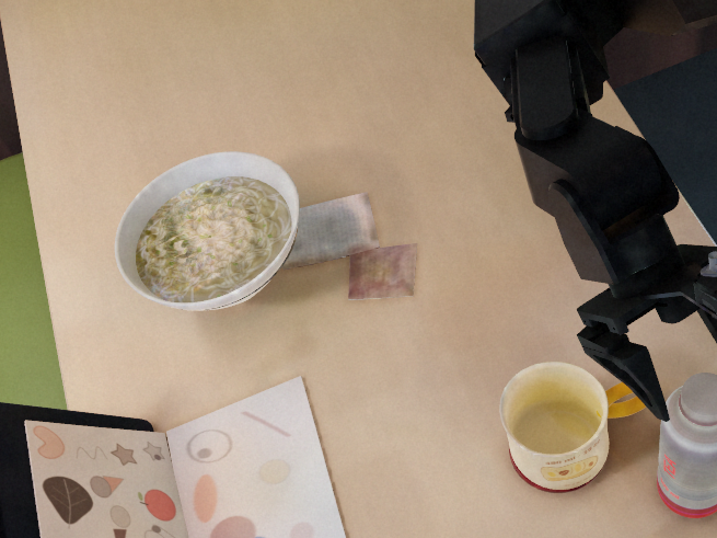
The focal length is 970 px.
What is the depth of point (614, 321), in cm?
68.7
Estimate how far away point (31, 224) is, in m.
1.635
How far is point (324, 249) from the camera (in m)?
1.125
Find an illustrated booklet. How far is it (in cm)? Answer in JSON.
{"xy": [176, 530], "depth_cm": 95.1}
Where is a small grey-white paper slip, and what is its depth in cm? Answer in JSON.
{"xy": [349, 226], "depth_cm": 113.7}
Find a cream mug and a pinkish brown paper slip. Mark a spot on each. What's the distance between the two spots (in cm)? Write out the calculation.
Cream mug: at (553, 432), depth ~ 94.2 cm
Pinkish brown paper slip: at (389, 267), depth ~ 109.4 cm
Gap across the image ~ 23.2 cm
Depth gap = 109.4 - 94.2 = 15.2 cm
Straight-line distance = sqrt(gap across the image**2 + depth gap**2) = sqrt(23.2**2 + 15.2**2) = 27.7 cm
